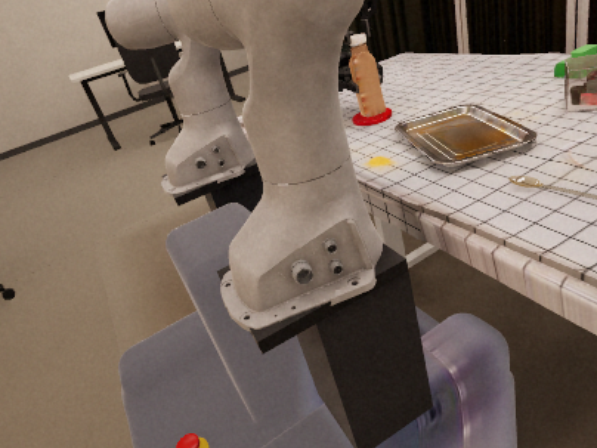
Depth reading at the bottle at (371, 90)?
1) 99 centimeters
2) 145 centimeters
1)
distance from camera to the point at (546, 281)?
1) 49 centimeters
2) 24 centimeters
1)
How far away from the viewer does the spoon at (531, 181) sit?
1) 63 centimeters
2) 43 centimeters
1)
